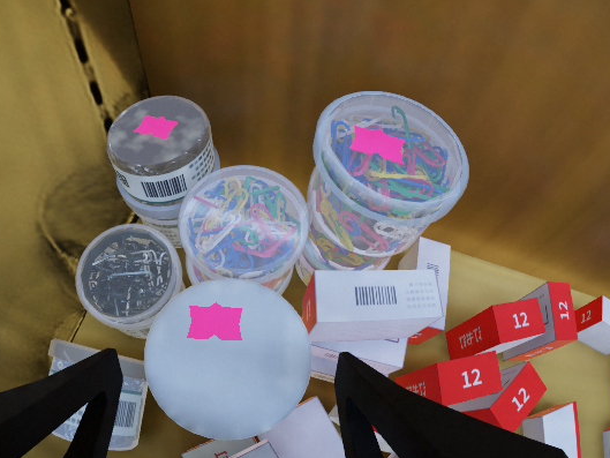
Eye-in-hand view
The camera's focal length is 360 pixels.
Checking the small box at (346,315) against the small tub at (171,130), the farther from the camera turns out to be the small tub.
The estimated depth of pixel (93,435) from the camera is 3.0 inches.
Between pixel (496,437) and pixel (147,348), the object deeper in the scene is pixel (147,348).
In camera coordinates, pixel (238,407) has a depth of 4.1 inches.
The direct distance between the small tub at (171,130) and pixel (238,407) works out to 4.8 inches.
